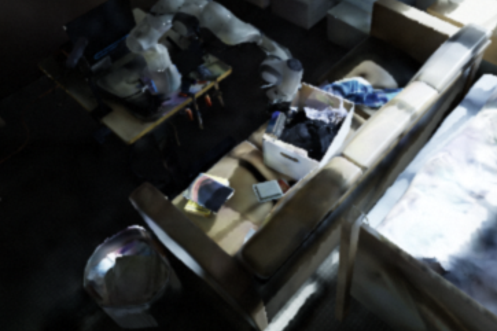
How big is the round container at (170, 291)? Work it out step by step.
Real size ≈ 53.0 cm
Edges: (99, 244), (172, 318)
Size in the image = √((172 − 99)² + (318 − 244)²) = 104 px
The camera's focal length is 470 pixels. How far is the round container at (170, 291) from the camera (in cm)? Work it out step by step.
Distance from the camera = focal length × real size / size in the image = 470 × 53.0 / 104 = 239.5 cm
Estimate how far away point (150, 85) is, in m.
2.33
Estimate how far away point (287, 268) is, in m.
2.02
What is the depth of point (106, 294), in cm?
225.6
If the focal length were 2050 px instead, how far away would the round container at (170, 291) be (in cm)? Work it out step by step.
Distance from the camera = focal length × real size / size in the image = 2050 × 53.0 / 104 = 1044.7 cm
